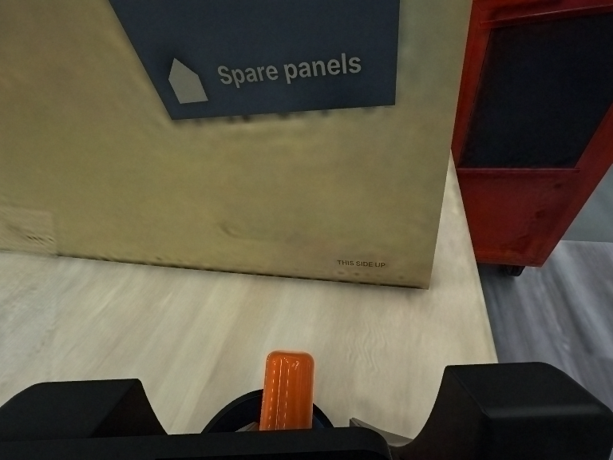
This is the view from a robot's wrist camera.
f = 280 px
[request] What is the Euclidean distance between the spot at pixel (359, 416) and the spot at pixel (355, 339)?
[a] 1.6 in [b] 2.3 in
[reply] [b] 2.3 in
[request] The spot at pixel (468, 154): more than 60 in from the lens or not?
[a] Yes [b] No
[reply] [b] No
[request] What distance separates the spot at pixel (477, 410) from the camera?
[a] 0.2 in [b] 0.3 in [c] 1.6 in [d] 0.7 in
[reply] [c] 1.6 in
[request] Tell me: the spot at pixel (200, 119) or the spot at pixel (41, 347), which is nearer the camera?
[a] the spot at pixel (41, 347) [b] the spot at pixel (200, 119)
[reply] [b] the spot at pixel (200, 119)
